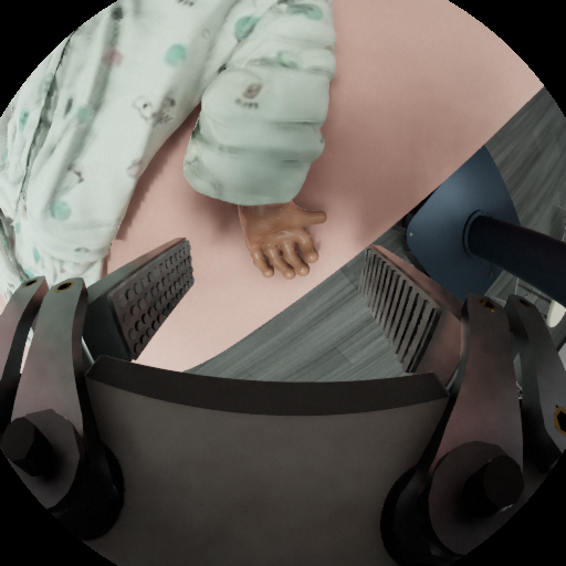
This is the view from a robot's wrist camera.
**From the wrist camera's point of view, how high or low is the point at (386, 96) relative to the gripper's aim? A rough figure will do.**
up 10 centimetres

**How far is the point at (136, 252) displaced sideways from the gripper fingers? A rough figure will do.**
left 10 centimetres

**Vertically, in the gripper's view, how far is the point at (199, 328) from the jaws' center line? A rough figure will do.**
down 6 centimetres

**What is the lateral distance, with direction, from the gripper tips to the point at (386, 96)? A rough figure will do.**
right 7 centimetres

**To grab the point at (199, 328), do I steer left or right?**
left

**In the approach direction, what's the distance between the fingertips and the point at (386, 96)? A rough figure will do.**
3 centimetres

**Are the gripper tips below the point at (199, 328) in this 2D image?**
no

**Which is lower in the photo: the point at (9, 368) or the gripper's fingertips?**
the point at (9, 368)

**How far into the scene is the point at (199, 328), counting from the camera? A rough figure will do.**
16 centimetres

